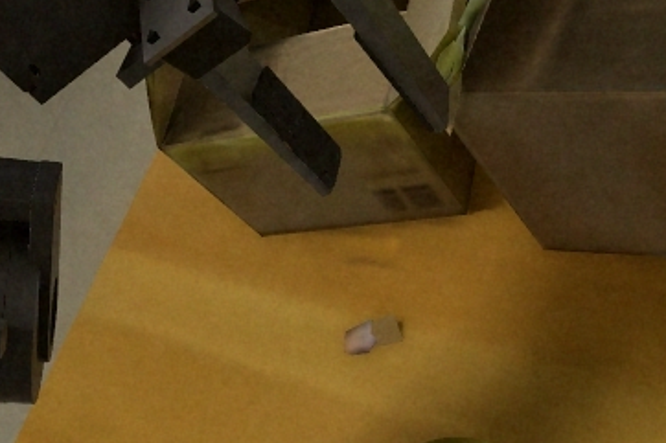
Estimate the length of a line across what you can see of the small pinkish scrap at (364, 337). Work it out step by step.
True size ≈ 3.4 cm
Edges: (344, 344), (397, 326)
Size in the image = √((397 - 344)² + (344 - 326)²) = 56 px
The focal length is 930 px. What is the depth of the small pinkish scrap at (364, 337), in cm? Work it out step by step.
Distance from the camera = focal length × true size / size in the image = 930 × 3.4 / 56 = 56.5 cm
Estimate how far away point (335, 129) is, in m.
0.478
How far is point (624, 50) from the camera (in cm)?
35.3
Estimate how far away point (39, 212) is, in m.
0.283
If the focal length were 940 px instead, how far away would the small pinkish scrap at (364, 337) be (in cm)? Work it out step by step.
Distance from the camera = focal length × true size / size in the image = 940 × 3.4 / 56 = 57.1 cm
